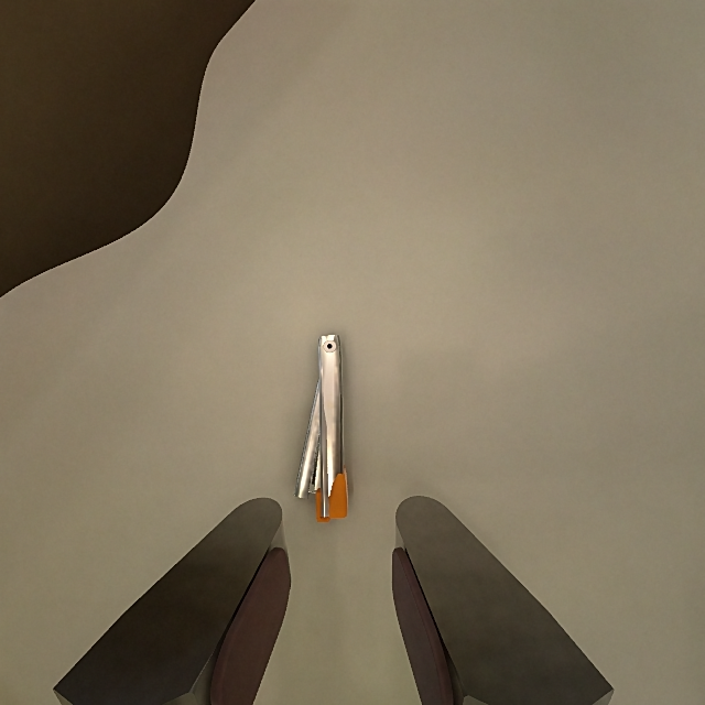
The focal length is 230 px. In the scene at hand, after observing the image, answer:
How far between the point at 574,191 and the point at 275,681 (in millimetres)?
347

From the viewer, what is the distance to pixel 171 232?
0.509 ft

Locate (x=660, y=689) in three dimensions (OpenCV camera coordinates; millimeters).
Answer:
(167, 183, 127)

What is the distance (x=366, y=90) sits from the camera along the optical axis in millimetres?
166

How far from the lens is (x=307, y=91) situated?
16.6 centimetres

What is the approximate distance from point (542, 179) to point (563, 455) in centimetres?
18.0

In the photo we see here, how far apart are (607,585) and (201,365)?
0.883 feet

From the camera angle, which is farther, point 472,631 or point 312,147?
point 312,147

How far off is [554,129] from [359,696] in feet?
1.213

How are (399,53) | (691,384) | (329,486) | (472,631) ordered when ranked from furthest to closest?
(399,53), (691,384), (329,486), (472,631)

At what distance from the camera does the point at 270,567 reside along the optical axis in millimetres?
71

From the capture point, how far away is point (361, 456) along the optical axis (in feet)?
0.460

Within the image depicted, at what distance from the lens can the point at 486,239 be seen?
0.507 ft

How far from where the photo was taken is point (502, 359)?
146 mm

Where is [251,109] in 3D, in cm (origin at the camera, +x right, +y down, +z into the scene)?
(-7.1, -17.1, 16.5)

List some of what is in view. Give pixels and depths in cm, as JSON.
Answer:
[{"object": "silver stapler", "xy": [331, 392], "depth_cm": 12.9}]

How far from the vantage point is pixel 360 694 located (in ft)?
0.417

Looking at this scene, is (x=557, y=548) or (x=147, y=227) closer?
(x=557, y=548)
